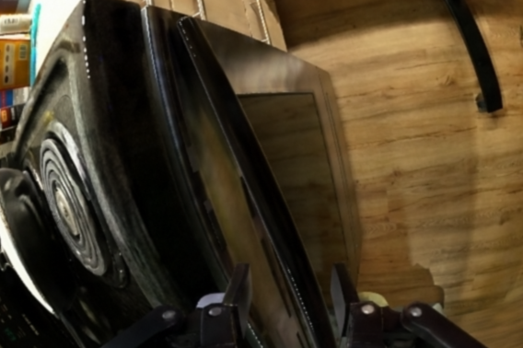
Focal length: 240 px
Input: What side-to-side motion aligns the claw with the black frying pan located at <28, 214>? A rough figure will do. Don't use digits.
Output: left: thirty-four centimetres
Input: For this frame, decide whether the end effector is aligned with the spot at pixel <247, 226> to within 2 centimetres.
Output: no
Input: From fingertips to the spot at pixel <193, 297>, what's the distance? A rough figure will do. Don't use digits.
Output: eight centimetres
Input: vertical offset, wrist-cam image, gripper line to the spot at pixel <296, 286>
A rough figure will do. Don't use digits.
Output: down: five centimetres
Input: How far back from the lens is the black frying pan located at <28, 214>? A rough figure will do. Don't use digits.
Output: eighteen centimetres
